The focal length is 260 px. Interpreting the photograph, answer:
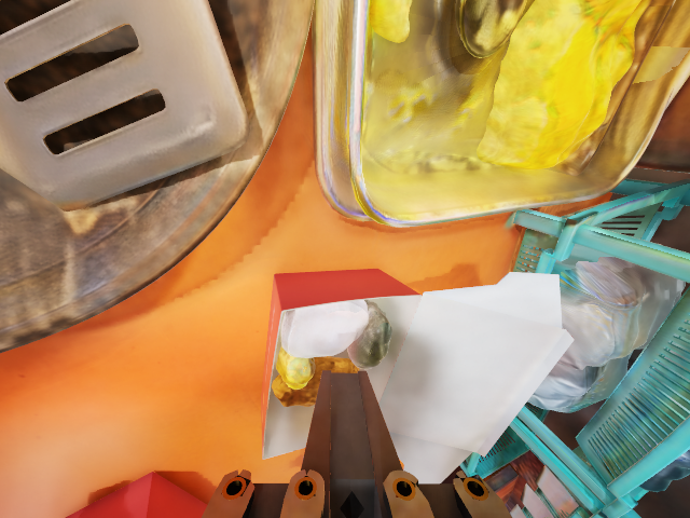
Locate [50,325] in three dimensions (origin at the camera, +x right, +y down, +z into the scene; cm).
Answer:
(-12.8, 2.8, 10.3)

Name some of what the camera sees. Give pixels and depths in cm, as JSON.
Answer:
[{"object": "slotted spatula", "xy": [153, 142], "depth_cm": 9.4}, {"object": "yellow food", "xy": [573, 44], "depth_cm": 18.3}]

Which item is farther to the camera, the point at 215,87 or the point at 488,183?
the point at 488,183

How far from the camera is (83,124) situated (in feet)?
0.319

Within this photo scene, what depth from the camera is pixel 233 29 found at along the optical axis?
9.7 cm

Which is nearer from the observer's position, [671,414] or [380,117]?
[380,117]

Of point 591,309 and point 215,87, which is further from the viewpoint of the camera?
point 591,309

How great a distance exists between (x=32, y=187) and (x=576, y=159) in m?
0.388

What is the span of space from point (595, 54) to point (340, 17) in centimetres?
19.6

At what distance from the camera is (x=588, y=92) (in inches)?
7.69

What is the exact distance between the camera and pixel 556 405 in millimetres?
348

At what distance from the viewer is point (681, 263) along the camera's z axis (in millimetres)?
196

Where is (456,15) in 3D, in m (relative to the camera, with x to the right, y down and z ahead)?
(0.065, -0.144, 0.155)

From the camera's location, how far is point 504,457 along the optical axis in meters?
0.595

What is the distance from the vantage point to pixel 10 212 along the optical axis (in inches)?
3.81

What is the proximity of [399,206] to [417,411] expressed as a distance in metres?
0.214

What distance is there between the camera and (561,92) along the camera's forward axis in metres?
0.192

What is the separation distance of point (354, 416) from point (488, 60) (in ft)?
0.800
